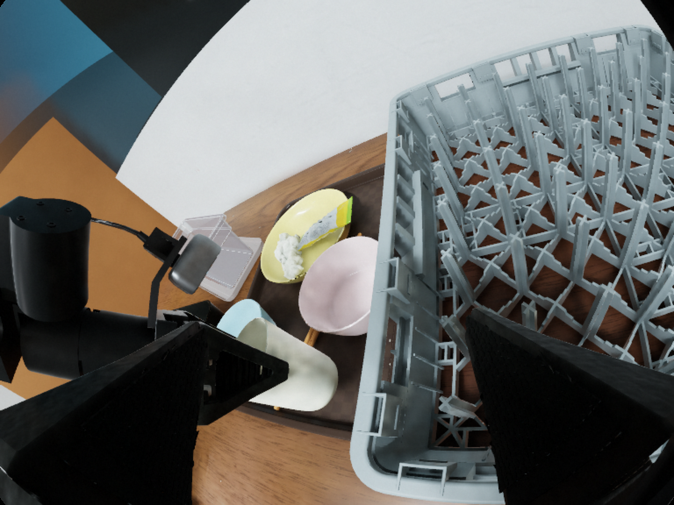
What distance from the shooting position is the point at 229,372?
180 millimetres

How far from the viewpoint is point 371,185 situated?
1.556 feet

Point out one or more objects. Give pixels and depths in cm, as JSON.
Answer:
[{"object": "white crumpled paper waste", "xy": [293, 261], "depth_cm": 44.4}, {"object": "grey dishwasher rack", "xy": [402, 458], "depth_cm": 16.1}]

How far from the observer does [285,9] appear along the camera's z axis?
0.37 meters

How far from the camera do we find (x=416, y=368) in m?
0.21

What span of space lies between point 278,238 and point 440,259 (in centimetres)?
31.6

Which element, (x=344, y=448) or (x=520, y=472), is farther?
(x=344, y=448)

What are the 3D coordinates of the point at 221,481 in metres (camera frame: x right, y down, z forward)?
(-0.168, 0.333, 0.300)

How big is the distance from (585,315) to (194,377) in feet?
0.95

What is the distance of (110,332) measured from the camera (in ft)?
0.48

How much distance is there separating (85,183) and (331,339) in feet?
3.33

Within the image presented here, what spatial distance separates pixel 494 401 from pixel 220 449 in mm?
430

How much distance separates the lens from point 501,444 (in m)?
0.06

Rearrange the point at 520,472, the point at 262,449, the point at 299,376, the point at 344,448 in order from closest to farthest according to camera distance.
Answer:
1. the point at 520,472
2. the point at 299,376
3. the point at 344,448
4. the point at 262,449

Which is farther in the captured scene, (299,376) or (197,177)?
(197,177)

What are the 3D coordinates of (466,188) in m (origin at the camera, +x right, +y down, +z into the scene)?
(0.160, -0.080, 0.325)

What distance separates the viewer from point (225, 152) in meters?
0.67

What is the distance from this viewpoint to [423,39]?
379 mm
